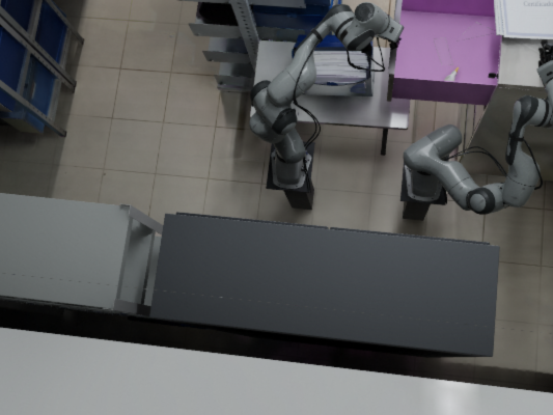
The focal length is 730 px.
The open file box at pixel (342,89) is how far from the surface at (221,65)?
1.13 meters

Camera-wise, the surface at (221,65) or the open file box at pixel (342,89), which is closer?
The open file box at pixel (342,89)

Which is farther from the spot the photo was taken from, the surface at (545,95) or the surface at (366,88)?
The surface at (366,88)

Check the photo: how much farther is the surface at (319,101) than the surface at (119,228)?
1.31 meters

